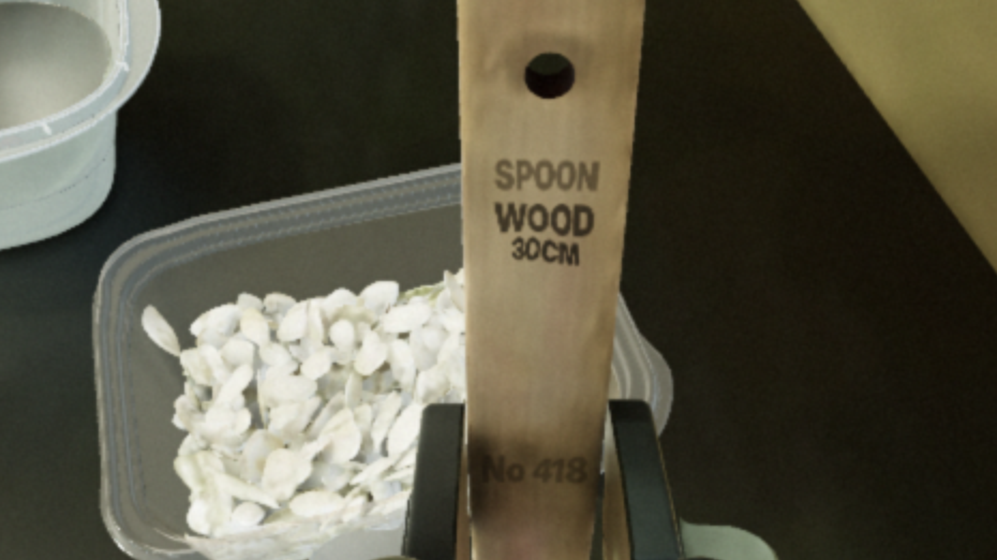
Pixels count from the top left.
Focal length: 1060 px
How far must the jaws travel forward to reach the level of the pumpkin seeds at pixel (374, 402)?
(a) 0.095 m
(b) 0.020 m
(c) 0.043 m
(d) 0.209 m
(d) 0.209 m
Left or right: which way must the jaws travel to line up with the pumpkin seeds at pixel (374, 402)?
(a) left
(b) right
(a) left
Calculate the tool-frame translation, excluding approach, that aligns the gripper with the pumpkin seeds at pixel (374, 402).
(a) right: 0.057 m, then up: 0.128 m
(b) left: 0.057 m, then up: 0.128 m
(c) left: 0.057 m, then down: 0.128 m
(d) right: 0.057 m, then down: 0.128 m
(c) left: 0.057 m, then down: 0.128 m
